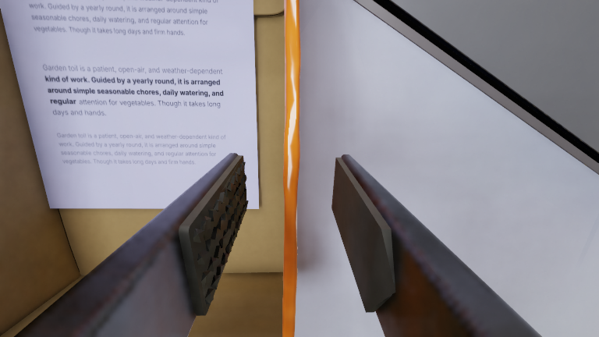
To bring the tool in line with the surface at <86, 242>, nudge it left.
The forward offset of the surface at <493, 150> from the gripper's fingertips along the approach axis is thirteen centimetres.
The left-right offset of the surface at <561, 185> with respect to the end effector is thirty-one centimetres right.
